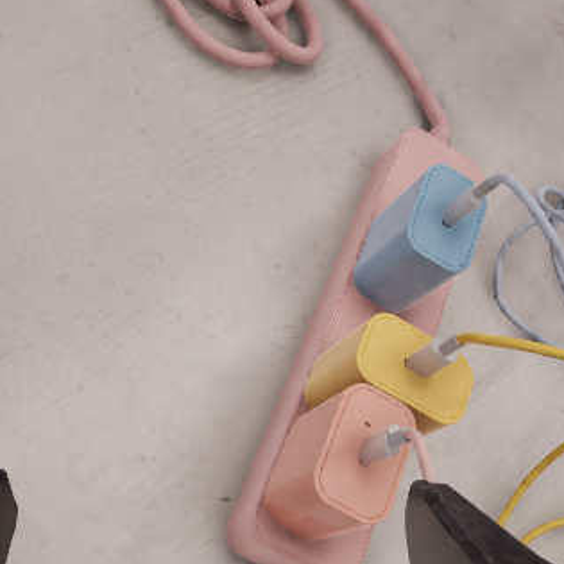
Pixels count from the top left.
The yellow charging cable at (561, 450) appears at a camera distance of 33.5 cm.
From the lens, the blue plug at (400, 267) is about 31.1 cm away.
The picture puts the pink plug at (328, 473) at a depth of 25.2 cm.
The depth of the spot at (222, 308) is 34.0 cm.
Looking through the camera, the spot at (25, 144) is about 33.5 cm away.
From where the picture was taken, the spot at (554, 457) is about 33.7 cm away.
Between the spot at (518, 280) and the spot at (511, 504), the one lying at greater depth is the spot at (518, 280).
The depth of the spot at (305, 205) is 37.7 cm.
